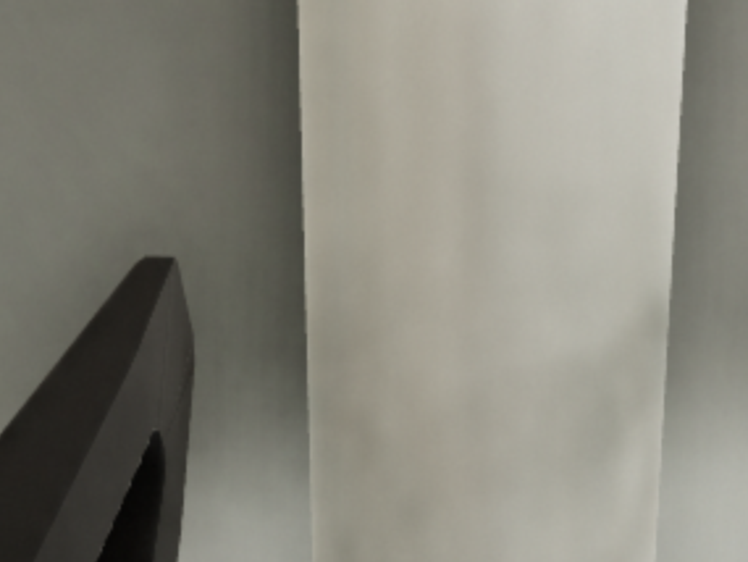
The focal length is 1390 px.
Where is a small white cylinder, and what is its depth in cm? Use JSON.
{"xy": [510, 397], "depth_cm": 11.6}
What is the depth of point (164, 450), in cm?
11.8
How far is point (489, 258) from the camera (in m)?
0.112
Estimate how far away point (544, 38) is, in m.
0.107
